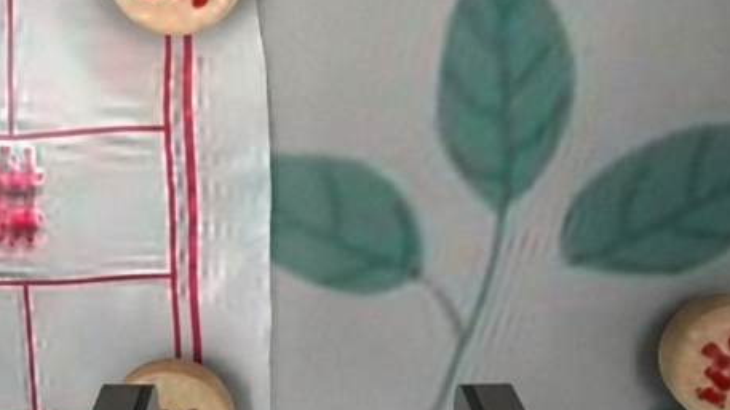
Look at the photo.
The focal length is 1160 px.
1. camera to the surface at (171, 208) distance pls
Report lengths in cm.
21.6 cm.
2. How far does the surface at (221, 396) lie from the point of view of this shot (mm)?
219 mm.
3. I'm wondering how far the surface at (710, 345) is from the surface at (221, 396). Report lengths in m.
0.093 m.
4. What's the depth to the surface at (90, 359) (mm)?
225 mm.
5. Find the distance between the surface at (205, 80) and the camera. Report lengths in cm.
21.2 cm.
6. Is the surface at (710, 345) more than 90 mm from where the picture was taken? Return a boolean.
True
